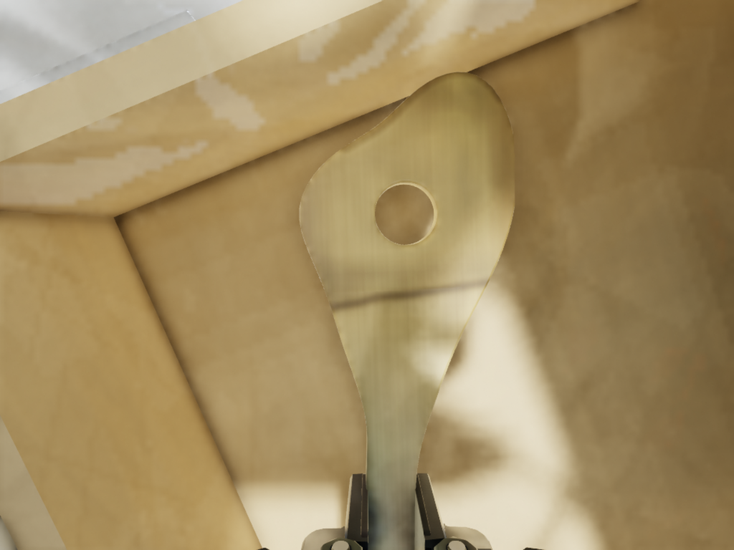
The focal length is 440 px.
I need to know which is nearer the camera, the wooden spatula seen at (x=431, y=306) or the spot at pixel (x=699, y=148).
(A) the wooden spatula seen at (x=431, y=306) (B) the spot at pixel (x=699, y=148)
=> (A) the wooden spatula seen at (x=431, y=306)
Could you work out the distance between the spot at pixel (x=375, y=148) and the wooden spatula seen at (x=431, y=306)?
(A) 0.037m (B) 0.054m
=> (B) 0.054m
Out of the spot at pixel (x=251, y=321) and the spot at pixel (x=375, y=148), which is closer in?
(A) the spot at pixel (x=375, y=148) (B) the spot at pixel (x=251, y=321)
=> (A) the spot at pixel (x=375, y=148)
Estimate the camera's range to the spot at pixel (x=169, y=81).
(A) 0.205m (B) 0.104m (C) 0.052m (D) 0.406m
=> (B) 0.104m
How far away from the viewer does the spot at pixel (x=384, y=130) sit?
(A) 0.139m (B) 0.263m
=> (A) 0.139m
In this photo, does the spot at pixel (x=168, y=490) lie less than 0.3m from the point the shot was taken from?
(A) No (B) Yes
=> (B) Yes
